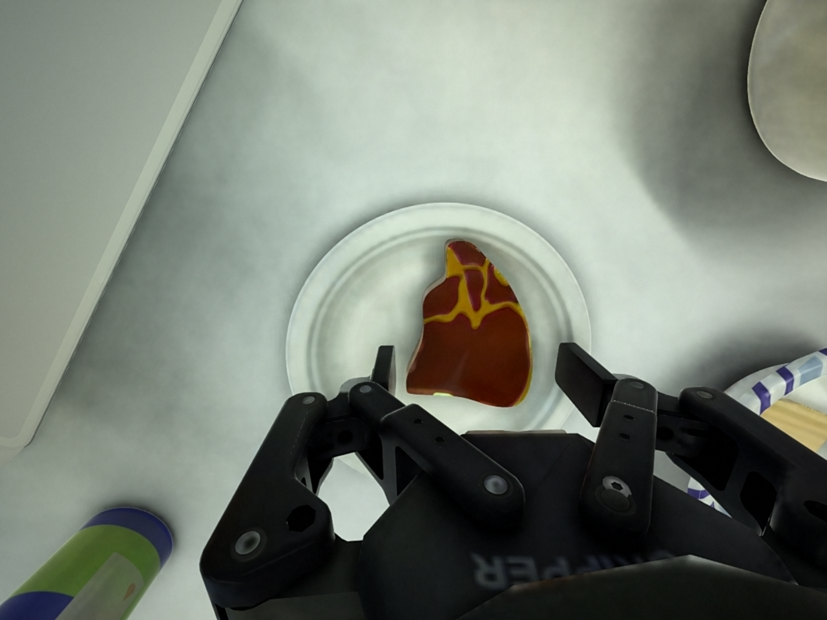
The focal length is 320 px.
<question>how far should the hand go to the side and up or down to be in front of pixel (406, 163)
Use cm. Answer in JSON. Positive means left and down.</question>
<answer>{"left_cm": 3.4, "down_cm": -9.1}</answer>
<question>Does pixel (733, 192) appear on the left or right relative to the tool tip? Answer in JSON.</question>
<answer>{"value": "right"}</answer>
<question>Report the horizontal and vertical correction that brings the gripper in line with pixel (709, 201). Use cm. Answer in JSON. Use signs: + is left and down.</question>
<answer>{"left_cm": -12.1, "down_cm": -7.5}</answer>
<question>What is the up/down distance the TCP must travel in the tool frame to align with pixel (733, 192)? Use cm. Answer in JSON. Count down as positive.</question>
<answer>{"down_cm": -7.9}</answer>
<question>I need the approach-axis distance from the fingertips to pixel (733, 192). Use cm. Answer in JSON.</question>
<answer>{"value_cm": 2.0}</answer>
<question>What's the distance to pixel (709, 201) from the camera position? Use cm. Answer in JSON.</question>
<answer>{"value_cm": 16.3}</answer>
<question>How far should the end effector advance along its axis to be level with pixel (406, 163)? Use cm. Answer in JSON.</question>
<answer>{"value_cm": 1.1}</answer>
